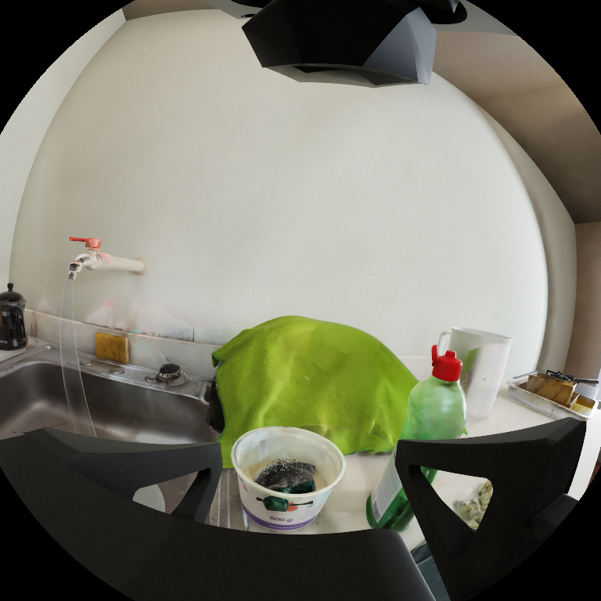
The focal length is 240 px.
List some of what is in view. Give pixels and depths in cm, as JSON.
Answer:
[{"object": "water tap", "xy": [96, 264], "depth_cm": 28.9}, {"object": "red bottle cap", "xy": [442, 364], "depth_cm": 17.7}, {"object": "yellow sponge", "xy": [114, 349], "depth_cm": 47.2}]

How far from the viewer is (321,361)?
38.0 cm

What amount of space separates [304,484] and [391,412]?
0.749ft

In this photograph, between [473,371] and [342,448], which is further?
[473,371]

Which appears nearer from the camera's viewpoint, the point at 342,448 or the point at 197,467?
the point at 197,467

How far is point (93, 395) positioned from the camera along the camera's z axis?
38.1 cm

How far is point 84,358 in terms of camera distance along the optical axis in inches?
17.07

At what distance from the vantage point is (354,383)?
0.372 meters

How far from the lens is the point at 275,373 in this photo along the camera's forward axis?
336 mm

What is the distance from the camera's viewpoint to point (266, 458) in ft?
0.815

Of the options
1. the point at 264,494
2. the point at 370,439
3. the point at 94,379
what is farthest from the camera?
the point at 94,379

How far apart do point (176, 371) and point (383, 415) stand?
0.443 meters

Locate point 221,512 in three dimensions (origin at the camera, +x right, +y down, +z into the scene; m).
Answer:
(-0.087, 0.234, 0.176)

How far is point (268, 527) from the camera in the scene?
0.164 m

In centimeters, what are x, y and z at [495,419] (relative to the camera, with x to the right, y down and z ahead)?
(49.5, 30.1, 40.1)

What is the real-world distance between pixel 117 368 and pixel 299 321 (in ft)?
1.542

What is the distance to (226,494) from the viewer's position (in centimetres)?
20.5

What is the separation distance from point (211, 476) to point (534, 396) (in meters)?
0.839
